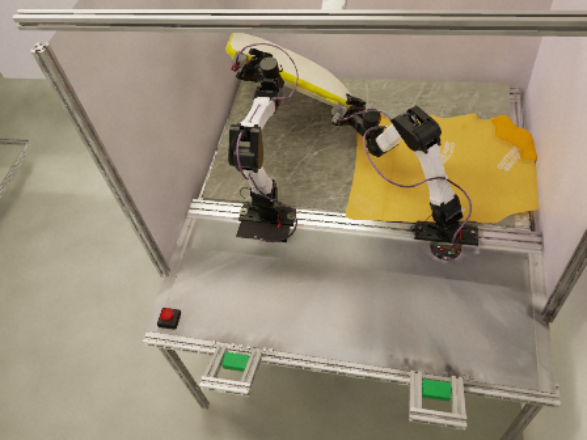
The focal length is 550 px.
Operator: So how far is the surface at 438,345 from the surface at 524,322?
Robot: They're about 0.26 meters apart.
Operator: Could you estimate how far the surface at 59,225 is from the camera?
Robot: Its depth is about 3.02 meters.
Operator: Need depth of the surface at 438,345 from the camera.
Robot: 1.62 meters or so.
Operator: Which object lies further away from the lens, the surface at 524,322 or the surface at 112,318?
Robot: Probably the surface at 112,318.
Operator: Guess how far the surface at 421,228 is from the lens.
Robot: The surface at 421,228 sits about 1.84 meters away.
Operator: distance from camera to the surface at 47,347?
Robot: Maybe 2.59 meters.
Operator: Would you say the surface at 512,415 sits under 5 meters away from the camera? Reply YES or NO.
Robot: YES.
